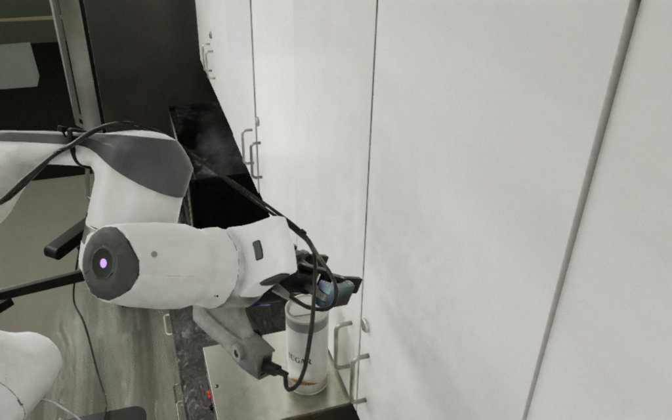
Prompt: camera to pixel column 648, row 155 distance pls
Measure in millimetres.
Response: 382mm

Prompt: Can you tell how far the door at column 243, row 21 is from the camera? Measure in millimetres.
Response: 1597mm

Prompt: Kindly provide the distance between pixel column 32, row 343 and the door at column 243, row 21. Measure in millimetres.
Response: 946mm

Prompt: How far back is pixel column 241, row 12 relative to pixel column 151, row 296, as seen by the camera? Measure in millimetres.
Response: 1022mm

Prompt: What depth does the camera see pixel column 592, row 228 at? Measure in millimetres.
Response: 440mm

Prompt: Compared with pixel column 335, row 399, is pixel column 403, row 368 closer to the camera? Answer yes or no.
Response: yes

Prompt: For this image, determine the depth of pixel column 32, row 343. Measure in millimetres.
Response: 1006mm

